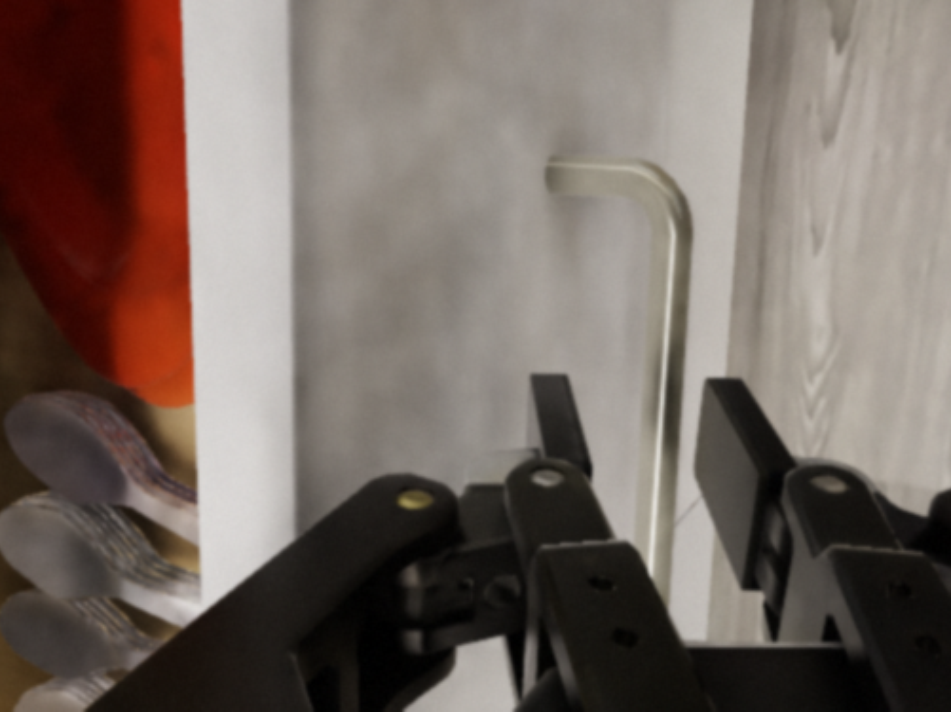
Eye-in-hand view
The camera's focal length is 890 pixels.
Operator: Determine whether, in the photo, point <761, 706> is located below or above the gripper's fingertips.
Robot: Below
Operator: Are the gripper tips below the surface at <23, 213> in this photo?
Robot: Yes
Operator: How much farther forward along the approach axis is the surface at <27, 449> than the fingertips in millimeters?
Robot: 106mm
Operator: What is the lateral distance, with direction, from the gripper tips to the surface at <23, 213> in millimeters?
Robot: Left: 169mm
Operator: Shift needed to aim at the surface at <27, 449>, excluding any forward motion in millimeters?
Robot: Left: 176mm, down: 61mm
